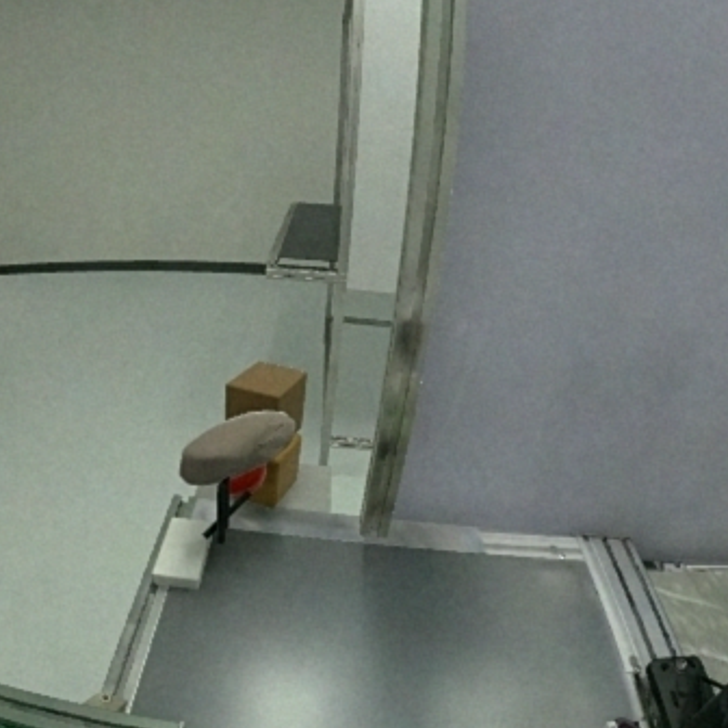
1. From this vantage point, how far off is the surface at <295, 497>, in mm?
593 millimeters
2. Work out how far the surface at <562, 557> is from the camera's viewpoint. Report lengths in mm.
553 millimeters
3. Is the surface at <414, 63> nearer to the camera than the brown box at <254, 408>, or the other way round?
The brown box at <254, 408>
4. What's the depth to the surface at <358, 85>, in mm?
1337 millimeters
